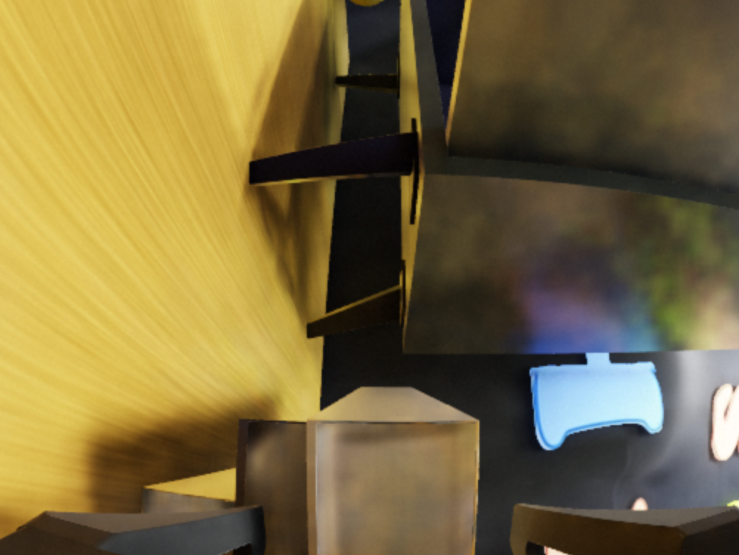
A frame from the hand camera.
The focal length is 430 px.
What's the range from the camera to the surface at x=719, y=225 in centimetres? 26.1 centimeters.
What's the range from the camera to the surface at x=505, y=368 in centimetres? 67.6 centimeters.
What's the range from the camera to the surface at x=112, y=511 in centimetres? 11.5 centimeters.
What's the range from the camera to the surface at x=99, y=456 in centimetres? 11.4 centimeters.
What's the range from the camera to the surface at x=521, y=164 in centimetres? 25.5 centimeters.
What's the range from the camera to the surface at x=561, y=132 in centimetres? 24.5 centimeters.
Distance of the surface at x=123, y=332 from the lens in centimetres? 13.7 centimeters.
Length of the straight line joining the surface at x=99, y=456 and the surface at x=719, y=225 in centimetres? 40.9 centimeters.
